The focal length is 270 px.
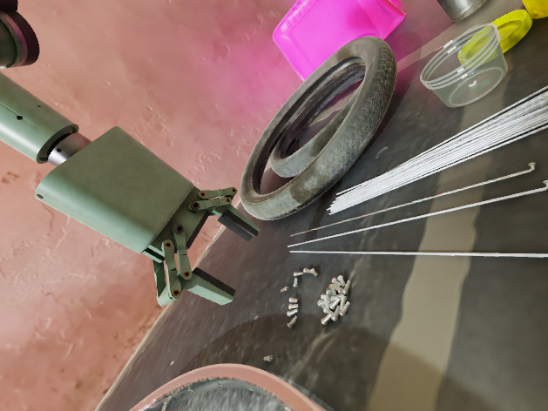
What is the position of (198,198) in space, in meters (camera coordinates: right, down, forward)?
(-0.085, -0.009, 0.313)

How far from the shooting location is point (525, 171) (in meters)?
0.182

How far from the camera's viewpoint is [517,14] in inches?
11.79

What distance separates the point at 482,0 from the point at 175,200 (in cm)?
54.2

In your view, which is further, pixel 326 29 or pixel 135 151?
pixel 326 29

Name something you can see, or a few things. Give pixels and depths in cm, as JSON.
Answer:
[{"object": "clear plastic cup", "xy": [487, 66], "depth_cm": 25.0}, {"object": "large black tyre", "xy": [369, 48], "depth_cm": 45.1}, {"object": "spoked bicycle wheel", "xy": [154, 400], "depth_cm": 33.0}]

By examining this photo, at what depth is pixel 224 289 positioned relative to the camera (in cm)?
28.5

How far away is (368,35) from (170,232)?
0.800m

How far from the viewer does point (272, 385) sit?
0.686 feet

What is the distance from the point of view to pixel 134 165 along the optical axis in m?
0.273

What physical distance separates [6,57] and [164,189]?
192mm

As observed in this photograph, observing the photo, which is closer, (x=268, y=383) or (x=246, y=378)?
(x=268, y=383)

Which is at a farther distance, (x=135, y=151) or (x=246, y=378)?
(x=135, y=151)

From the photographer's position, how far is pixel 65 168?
0.233 m

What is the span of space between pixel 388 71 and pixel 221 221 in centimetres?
32.8

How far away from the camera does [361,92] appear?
0.391m

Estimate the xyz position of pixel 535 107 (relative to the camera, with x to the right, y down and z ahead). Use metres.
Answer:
(0.218, -0.082, 0.206)

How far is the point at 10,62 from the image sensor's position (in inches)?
11.35
